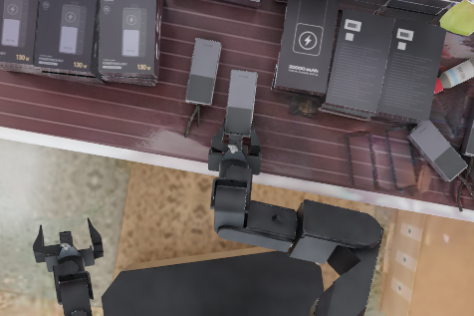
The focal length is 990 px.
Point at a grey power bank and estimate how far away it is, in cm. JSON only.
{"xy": [237, 112], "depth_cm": 195.2}
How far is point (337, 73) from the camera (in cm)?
190.1
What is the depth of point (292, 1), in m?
1.889
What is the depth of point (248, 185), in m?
1.889
